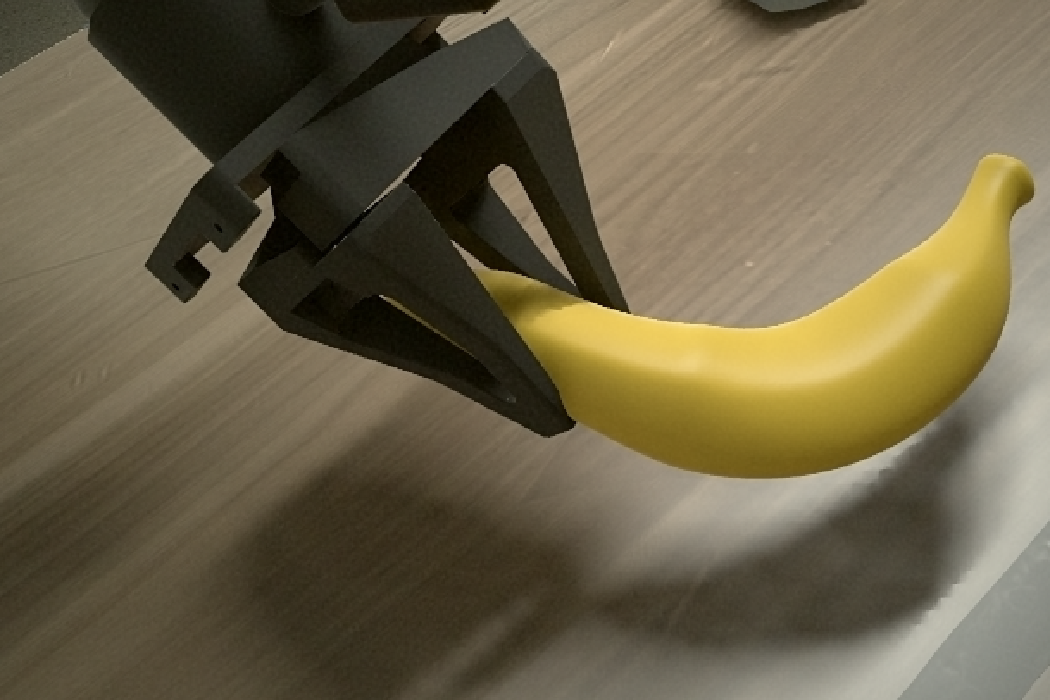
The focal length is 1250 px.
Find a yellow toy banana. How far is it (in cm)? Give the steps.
Position in the image: (862, 345)
Edges: (558, 390), (1010, 290)
Span in the image = sqrt((1010 - 558)^2 + (390 - 290)^2) = 463 px
True span ≈ 11.4 cm
Depth = focal length * true span / span in the image = 1250 * 11.4 / 463 = 30.8 cm
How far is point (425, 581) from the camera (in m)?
0.350
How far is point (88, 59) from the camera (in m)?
0.554
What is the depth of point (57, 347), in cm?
43.6
